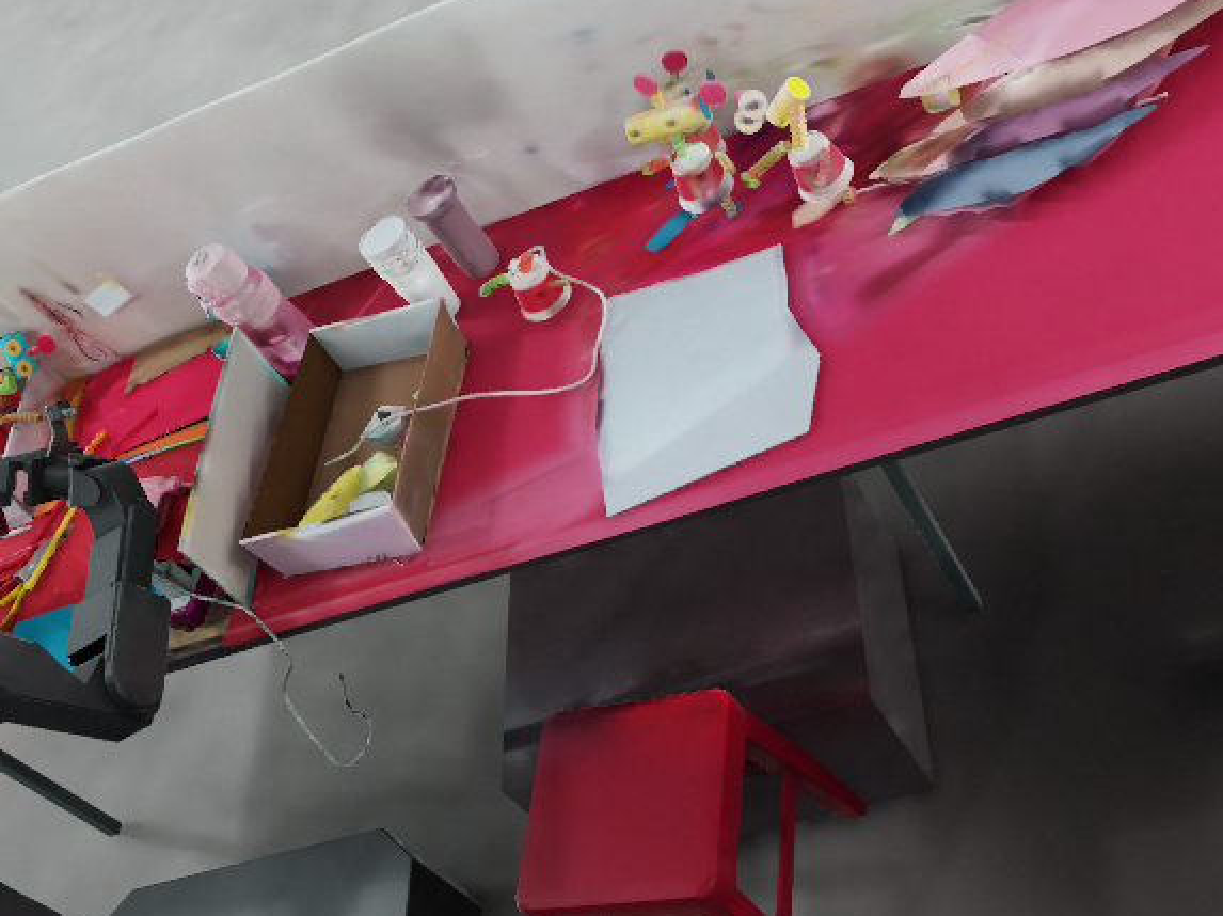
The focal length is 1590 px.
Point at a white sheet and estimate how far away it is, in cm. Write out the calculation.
Location: (671, 389)
Edges: (597, 411), (806, 336)
Span in the image = √((806 − 597)² + (411 − 336)²) = 222 px
True span ≈ 29.5 cm
Distance from the camera = focal length × true span / span in the image = 1590 × 29.5 / 222 = 211.3 cm
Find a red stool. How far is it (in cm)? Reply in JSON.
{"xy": [634, 799], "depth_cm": 205.1}
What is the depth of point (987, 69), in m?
1.99
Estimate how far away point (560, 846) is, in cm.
205.4
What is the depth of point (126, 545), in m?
2.06
